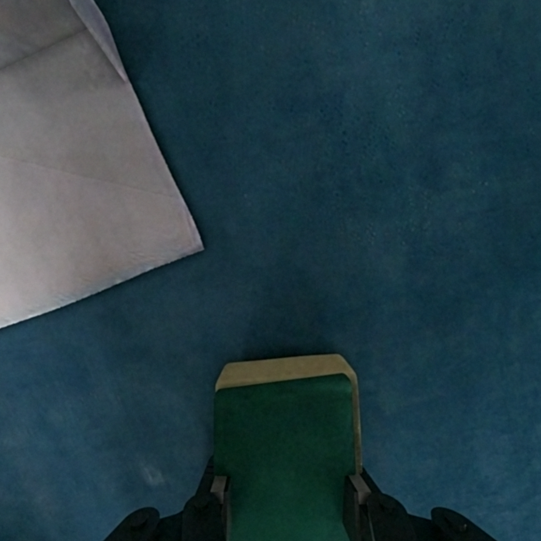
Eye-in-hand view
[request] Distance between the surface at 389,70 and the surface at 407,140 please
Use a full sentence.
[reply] The straight-line distance between the surface at 389,70 and the surface at 407,140 is 3.5 centimetres.
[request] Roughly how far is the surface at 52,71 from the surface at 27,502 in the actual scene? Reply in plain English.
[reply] Straight-line distance, the surface at 52,71 to the surface at 27,502: 25.4 centimetres.
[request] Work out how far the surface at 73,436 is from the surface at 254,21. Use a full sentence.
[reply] A string stretched from the surface at 73,436 to the surface at 254,21 would measure 25.4 centimetres.
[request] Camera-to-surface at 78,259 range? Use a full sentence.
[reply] The surface at 78,259 appears at a camera distance of 10.8 centimetres.
